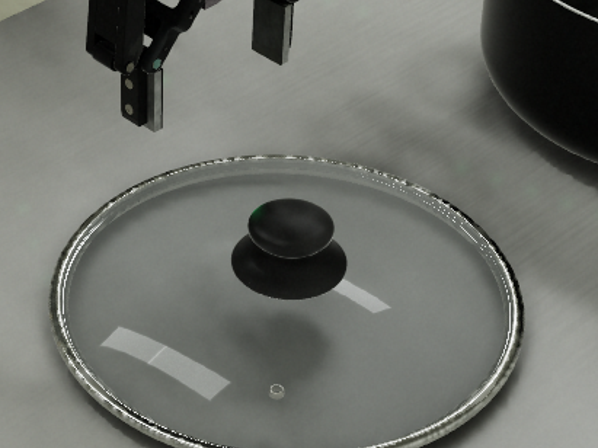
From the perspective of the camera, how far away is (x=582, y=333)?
0.919m

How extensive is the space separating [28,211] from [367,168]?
0.191 m

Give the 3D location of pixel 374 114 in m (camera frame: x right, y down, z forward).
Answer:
(0.045, -0.066, 1.067)

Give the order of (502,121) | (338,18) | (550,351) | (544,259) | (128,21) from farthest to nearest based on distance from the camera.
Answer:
(338,18), (502,121), (544,259), (550,351), (128,21)

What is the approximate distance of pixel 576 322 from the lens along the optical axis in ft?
3.039

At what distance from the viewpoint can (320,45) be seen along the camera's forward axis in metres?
1.125

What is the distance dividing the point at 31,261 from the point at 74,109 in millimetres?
143

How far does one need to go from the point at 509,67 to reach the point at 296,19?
0.573ft

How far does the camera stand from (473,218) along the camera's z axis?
0.991 m

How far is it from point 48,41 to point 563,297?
0.375m

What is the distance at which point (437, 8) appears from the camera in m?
1.167

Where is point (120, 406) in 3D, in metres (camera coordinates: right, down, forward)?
(-0.085, 0.087, 0.845)

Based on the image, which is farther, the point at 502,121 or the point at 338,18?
the point at 338,18

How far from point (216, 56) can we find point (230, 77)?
1.02 inches

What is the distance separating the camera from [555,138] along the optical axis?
1.026 meters

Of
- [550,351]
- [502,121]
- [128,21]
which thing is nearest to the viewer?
[128,21]

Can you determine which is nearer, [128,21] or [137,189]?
[128,21]

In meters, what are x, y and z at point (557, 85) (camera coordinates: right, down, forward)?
(0.145, -0.078, 1.000)

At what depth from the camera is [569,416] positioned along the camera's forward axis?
0.870 meters

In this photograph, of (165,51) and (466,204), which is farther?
(466,204)

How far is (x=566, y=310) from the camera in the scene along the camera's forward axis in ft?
3.062

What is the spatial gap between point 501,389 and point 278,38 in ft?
0.713

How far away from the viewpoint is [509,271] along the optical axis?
94.0 cm
